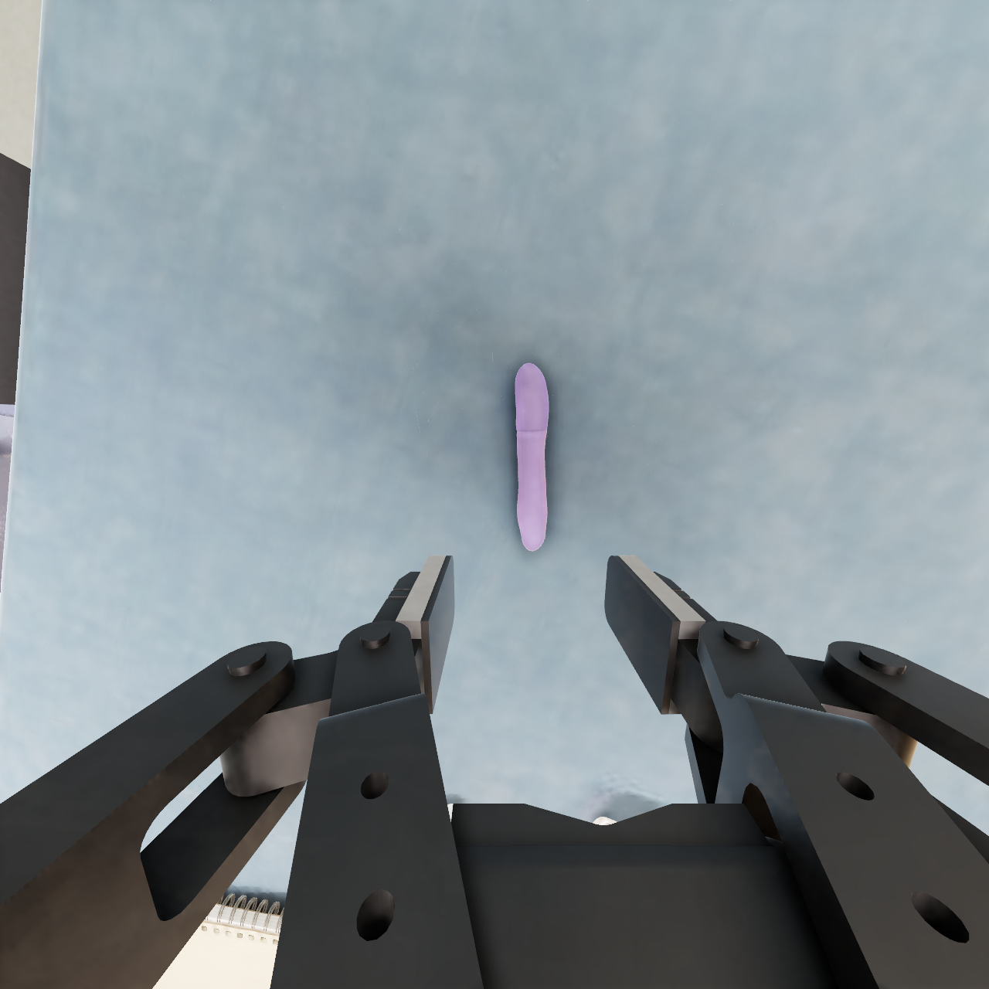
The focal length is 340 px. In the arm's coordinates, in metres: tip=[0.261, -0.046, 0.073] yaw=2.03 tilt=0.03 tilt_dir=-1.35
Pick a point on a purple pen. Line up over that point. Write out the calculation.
Purple pen: at (535, 477)
Spot straight below the gripper: (520, 519)
Error right in the picture ≈ 0.007 m
Error up in the picture ≈ 0.022 m
Picture right, in the arm's axes = (cos(yaw), sin(yaw)) = (cos(2.03), sin(2.03)) = (-0.443, 0.896)
Picture up, in the arm's axes = (-sin(yaw), cos(yaw)) = (-0.896, -0.443)
Move = error right × picture right + error up × picture up = 0.007 × (-0.443, 0.896) + 0.022 × (-0.896, -0.443) = (-0.023, -0.003) m
Target = tip + move = (0.261, -0.046) + (-0.023, -0.003) = (0.238, -0.049) m
Length of the move = √((-0.023)² + (-0.003)²) = 0.023 m
Already lined up (within 0.02 m)? 0.023 ≥ 0.02, so no
